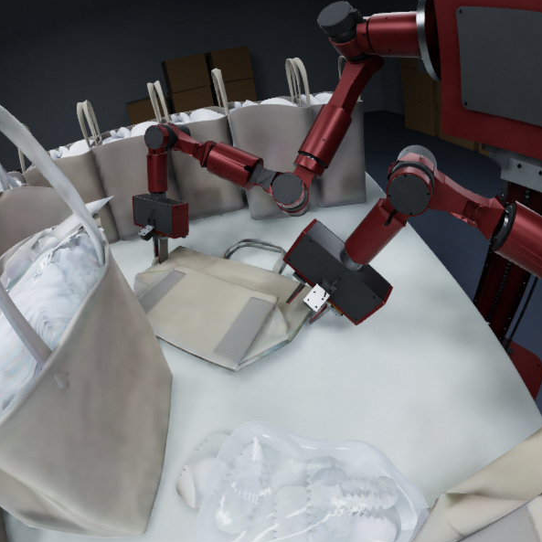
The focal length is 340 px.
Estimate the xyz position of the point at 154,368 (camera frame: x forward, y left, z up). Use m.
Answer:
(0.414, 0.149, -0.131)

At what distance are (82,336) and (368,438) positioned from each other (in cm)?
39.4

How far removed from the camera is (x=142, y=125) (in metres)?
0.920

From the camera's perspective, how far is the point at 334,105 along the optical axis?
64.8 centimetres

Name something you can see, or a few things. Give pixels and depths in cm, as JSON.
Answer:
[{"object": "upright stuffed beige tote", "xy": [44, 345], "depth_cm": 18.2}, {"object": "folded beige tote", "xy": [194, 305], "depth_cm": 62.5}]

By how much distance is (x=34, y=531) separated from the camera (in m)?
0.287

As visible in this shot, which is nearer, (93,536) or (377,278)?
(93,536)

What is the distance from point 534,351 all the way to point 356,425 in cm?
145.4

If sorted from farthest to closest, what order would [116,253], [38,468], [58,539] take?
[116,253], [58,539], [38,468]

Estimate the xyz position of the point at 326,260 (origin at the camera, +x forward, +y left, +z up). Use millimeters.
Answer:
(487, -81, 15)

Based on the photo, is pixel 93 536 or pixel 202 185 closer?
pixel 93 536

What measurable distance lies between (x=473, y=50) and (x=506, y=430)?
0.557 m

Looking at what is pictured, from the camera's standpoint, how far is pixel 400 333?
0.576 meters

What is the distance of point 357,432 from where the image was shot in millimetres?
435

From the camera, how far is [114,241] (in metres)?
0.930

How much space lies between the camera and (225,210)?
1007mm

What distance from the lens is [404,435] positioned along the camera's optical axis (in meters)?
0.420

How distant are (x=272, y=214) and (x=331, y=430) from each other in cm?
64.1
